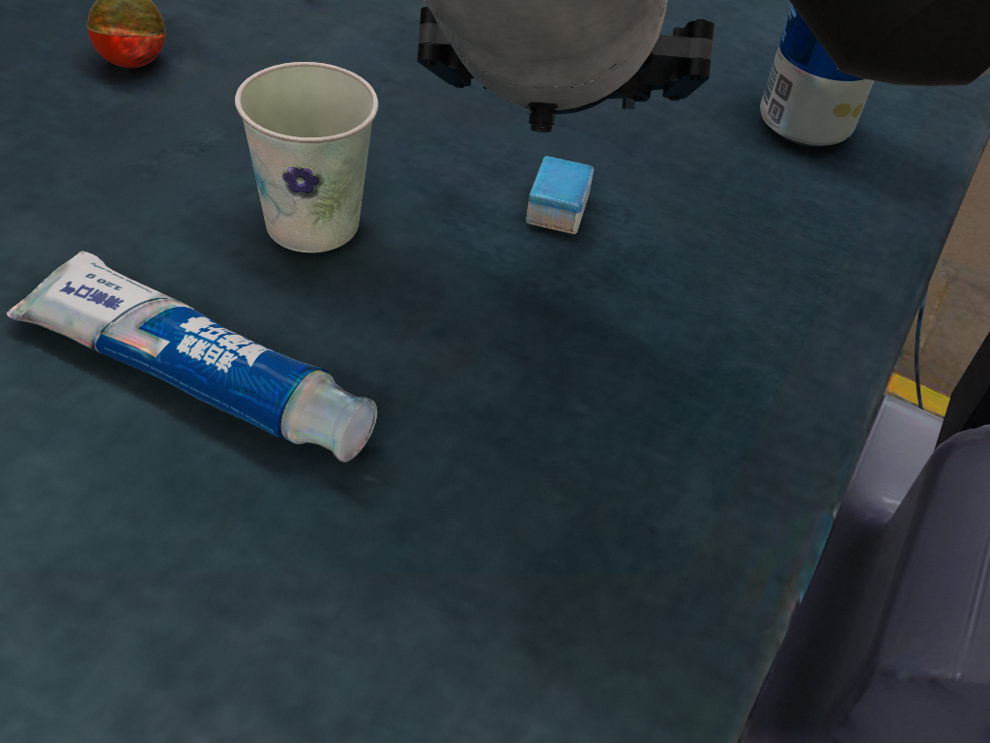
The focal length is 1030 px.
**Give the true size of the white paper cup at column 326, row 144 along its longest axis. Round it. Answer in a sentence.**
The longest visible dimension of the white paper cup at column 326, row 144 is 10 centimeters.

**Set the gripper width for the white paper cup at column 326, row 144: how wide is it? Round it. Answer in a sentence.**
The white paper cup at column 326, row 144 is roughly 6 centimeters across.

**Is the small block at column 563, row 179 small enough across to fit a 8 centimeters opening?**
yes

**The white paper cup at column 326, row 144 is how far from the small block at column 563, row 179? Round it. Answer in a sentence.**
As the crow flies, the small block at column 563, row 179 to the white paper cup at column 326, row 144 is 16 centimeters.

